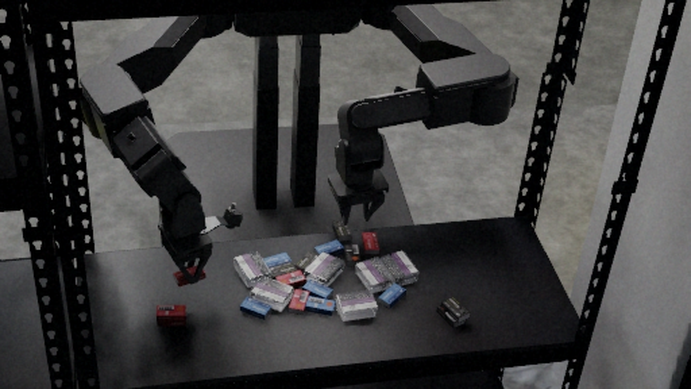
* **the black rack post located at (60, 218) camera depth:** 1.66 meters
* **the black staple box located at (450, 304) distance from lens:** 2.09 meters
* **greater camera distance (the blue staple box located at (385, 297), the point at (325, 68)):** the point at (325, 68)
